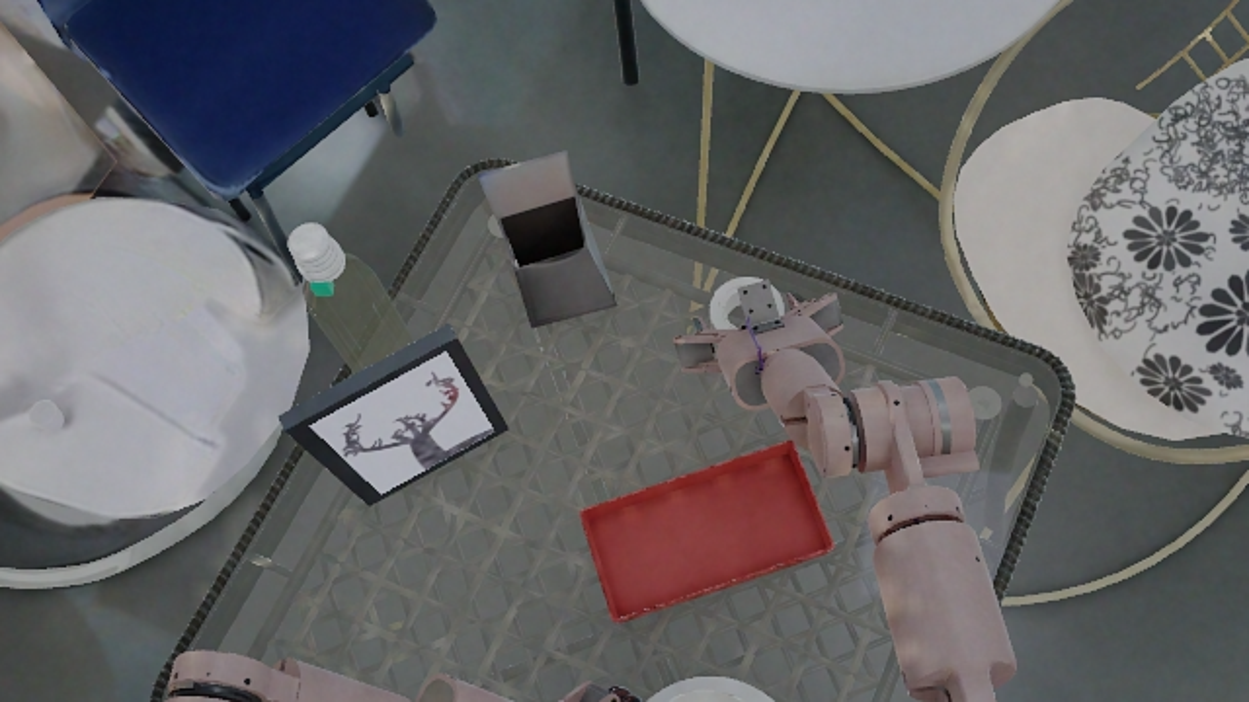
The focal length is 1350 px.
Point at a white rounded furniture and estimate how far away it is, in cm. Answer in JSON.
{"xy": [151, 404], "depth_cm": 170.5}
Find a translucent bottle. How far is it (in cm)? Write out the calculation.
Position in the image: (338, 291)
Edge pixels: (310, 311), (374, 273)
Size in pixels = sqrt((374 - 310)**2 + (311 - 273)**2) = 74 px
Actual size ~ 6.2 cm
Distance = focal length * actual size / size in pixels = 1350 * 6.2 / 74 = 113.1 cm
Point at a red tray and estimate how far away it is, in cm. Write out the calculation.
Position in the image: (660, 529)
Edge pixels: (595, 568), (814, 495)
Size in pixels = sqrt((814 - 595)**2 + (568 - 495)**2) = 231 px
Actual size ~ 20.0 cm
Distance = focal length * actual size / size in pixels = 1350 * 20.0 / 231 = 116.9 cm
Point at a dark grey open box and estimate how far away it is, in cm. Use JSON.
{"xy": [539, 219], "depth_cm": 123.2}
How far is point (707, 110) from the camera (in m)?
1.625
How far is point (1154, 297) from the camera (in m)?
1.419
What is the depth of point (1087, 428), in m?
1.359
